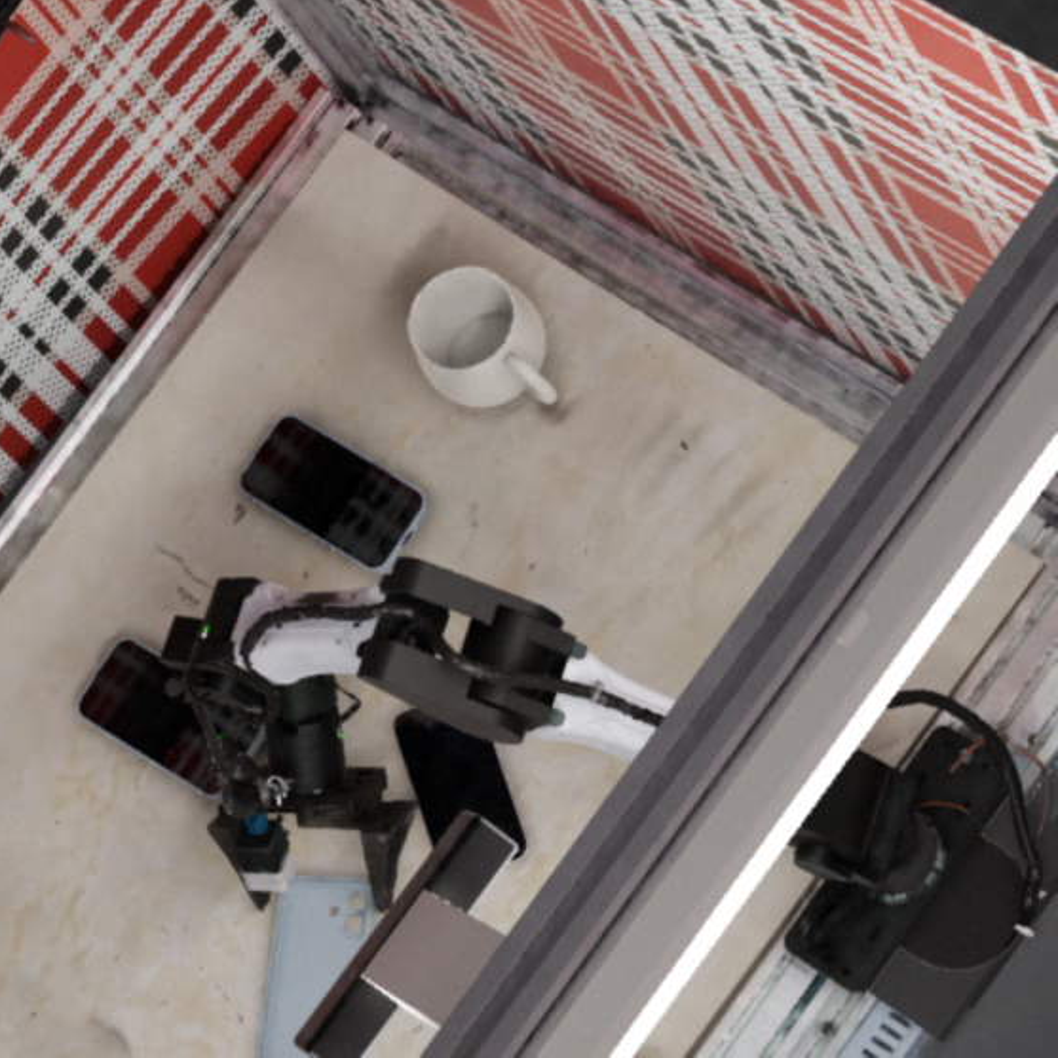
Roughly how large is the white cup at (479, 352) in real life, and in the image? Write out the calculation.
Actual span ~ 10.8 cm
Endpoints: (464, 266), (489, 406)
Apparent span = sqrt((489 - 464)**2 + (406 - 266)**2) = 142 px
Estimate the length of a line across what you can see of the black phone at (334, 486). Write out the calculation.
Actual span ~ 6.9 cm
Endpoints: (308, 529), (354, 454)
Apparent span = sqrt((354 - 308)**2 + (529 - 454)**2) = 88 px
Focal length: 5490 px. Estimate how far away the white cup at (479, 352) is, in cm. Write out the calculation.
Distance from the camera = focal length * actual span / apparent span = 5490 * 10.8 / 142 = 417.5 cm
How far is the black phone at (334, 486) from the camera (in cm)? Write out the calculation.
Distance from the camera = focal length * actual span / apparent span = 5490 * 6.9 / 88 = 430.5 cm
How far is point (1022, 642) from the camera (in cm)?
399.8
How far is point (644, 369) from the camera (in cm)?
417.9
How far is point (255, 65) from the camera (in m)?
4.317
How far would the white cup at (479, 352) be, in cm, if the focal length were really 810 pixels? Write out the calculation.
Distance from the camera = focal length * actual span / apparent span = 810 * 10.8 / 142 = 61.6 cm
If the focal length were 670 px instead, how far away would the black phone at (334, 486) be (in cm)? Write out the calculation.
Distance from the camera = focal length * actual span / apparent span = 670 * 6.9 / 88 = 52.5 cm
